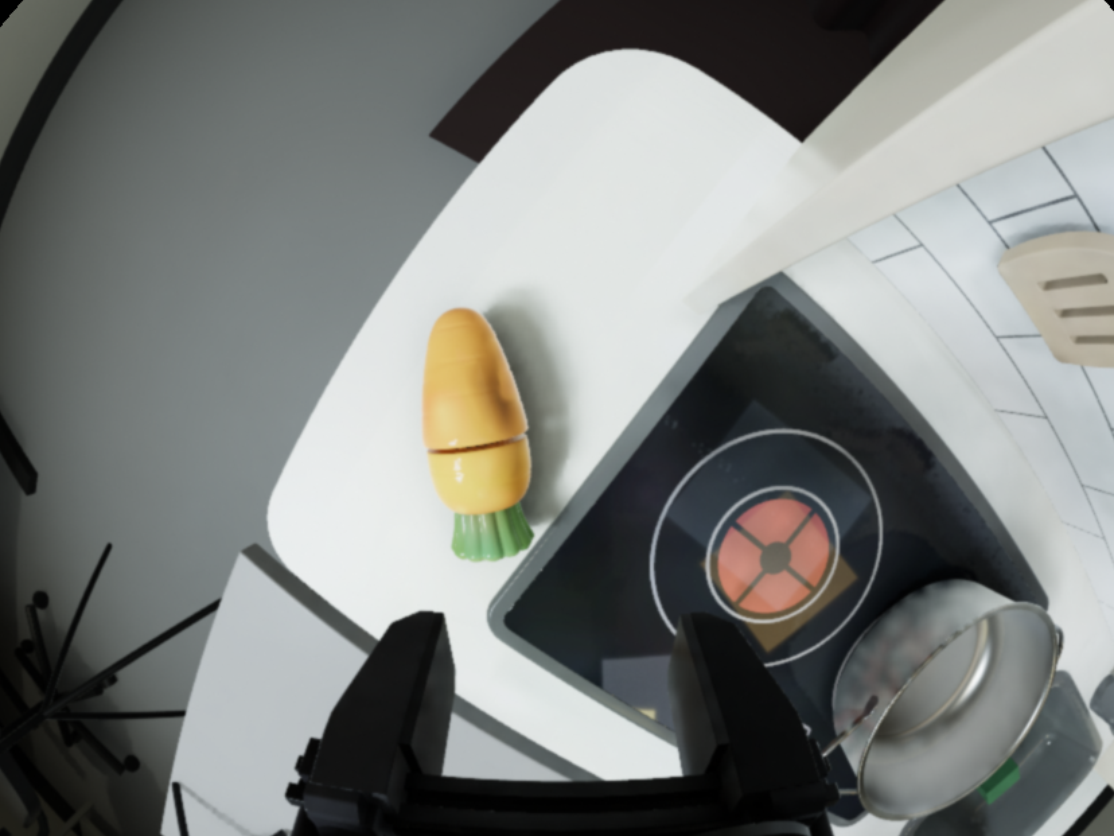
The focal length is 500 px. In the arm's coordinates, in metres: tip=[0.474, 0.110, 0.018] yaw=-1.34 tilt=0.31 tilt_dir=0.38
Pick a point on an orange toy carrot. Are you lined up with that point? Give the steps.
Orange toy carrot: at (470, 400)
Where the gripper would land: (573, 531)
Offset right in the picture: about -0.032 m
Offset up in the picture: about 0.053 m
Picture right, in the arm's axes = (cos(yaw), sin(yaw)) = (cos(-1.34), sin(-1.34)) = (0.229, -0.973)
Picture up, in the arm's axes = (-sin(yaw), cos(yaw)) = (0.973, 0.229)
Move = offset right * picture right + offset up * picture up = -0.032 * (0.229, -0.973) + 0.053 * (0.973, 0.229) = (0.044, 0.043) m
Goal = tip + move = (0.474, 0.110) + (0.044, 0.043) = (0.518, 0.153) m
Length of the move = sqrt(0.044^2 + 0.043^2) = 0.062 m
Lined up (within 0.02 m)? 0.062 >= 0.02, so no
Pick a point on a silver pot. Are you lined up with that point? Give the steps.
Silver pot: at (980, 654)
Where the gripper would land: (573, 531)
Offset right in the picture: about 0.228 m
Offset up in the picture: about -0.075 m
Picture right, in the arm's axes = (cos(yaw), sin(yaw)) = (cos(-1.34), sin(-1.34)) = (0.229, -0.973)
Picture up, in the arm's axes = (-sin(yaw), cos(yaw)) = (0.973, 0.229)
Move = offset right * picture right + offset up * picture up = 0.228 * (0.229, -0.973) + (-0.075) * (0.973, 0.229) = (-0.021, -0.239) m
Goal = tip + move = (0.474, 0.110) + (-0.021, -0.239) = (0.453, -0.129) m
Length of the move = sqrt((-0.021)^2 + (-0.239)^2) = 0.240 m
Lined up (within 0.02 m)? 0.240 >= 0.02, so no
